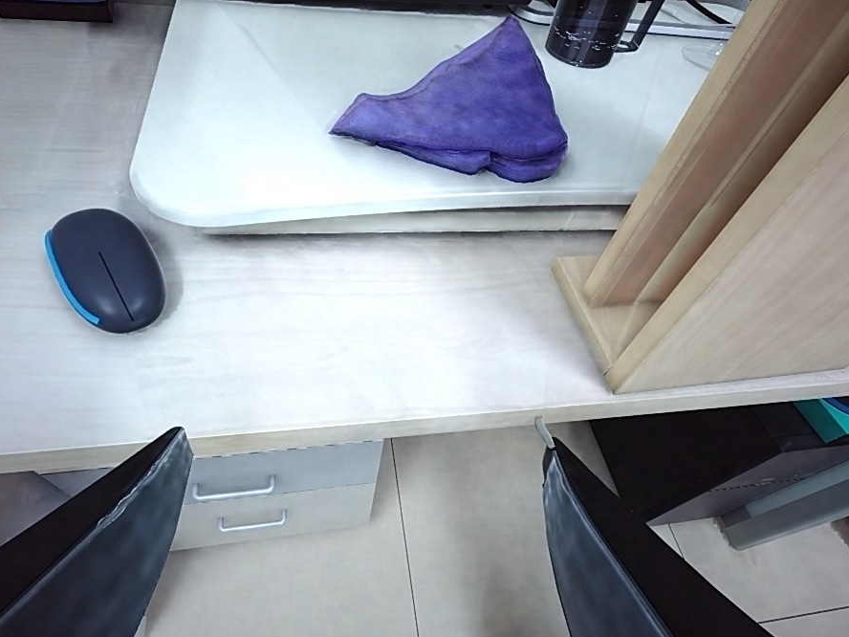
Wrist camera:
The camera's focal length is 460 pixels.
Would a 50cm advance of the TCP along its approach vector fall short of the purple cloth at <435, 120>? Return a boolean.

False

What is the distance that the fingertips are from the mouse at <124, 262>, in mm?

The gap is 266mm.

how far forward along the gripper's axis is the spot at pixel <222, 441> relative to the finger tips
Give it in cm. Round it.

Estimated 12cm.

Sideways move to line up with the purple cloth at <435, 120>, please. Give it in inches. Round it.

Probably 1in right.

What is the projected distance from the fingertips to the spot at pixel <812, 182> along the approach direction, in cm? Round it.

I'd say 12cm.

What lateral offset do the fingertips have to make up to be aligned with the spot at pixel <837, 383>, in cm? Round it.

Just about 33cm right.

